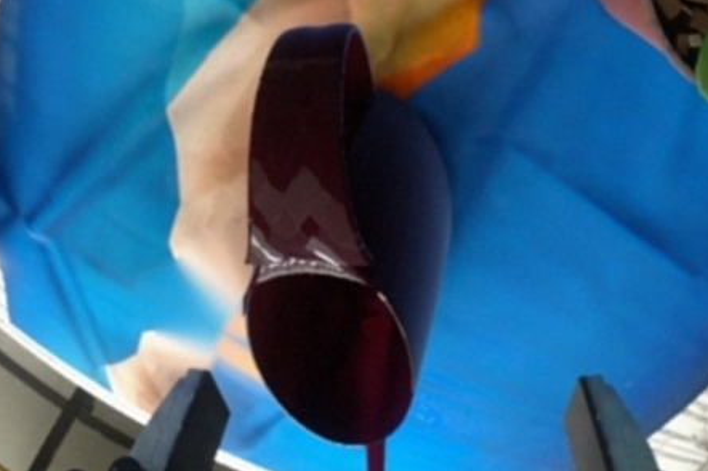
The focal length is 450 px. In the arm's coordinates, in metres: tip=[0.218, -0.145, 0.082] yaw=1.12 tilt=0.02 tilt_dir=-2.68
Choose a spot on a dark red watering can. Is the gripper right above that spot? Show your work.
Dark red watering can: pixel (330, 338)
Where the gripper would land: (407, 198)
Gap right in the picture: about -0.055 m
Gap up in the picture: about -0.121 m
Picture right, in the arm's axes = (cos(yaw), sin(yaw)) = (cos(1.12), sin(1.12)) = (0.436, 0.900)
Picture up, in the arm's axes = (-sin(yaw), cos(yaw)) = (-0.900, 0.436)
Move = gap right * picture right + gap up * picture up = -0.055 * (0.436, 0.900) + (-0.121) * (-0.900, 0.436) = (0.085, -0.102) m
Target = tip + move = (0.218, -0.145) + (0.085, -0.102) = (0.303, -0.247) m
Length of the move = sqrt(0.085^2 + (-0.102)^2) = 0.133 m
Lined up (within 0.02 m)? 0.133 >= 0.02, so no
